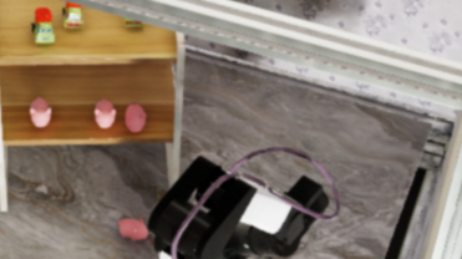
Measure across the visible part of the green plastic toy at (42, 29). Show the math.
Physical span ≈ 5.3 cm
Opposite edges: (42, 7), (42, 42)
Span in the image = 42 − 7 = 35 px
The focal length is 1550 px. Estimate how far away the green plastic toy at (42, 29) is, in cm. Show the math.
Distance from the camera = focal length × physical span / span in the image = 1550 × 5.3 / 35 = 234.7 cm
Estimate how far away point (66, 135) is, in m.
2.460
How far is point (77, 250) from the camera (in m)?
2.513
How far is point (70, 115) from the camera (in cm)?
249.1
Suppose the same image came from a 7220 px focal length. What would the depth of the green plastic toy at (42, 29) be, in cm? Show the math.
Distance from the camera = focal length × physical span / span in the image = 7220 × 5.3 / 35 = 1093.3 cm
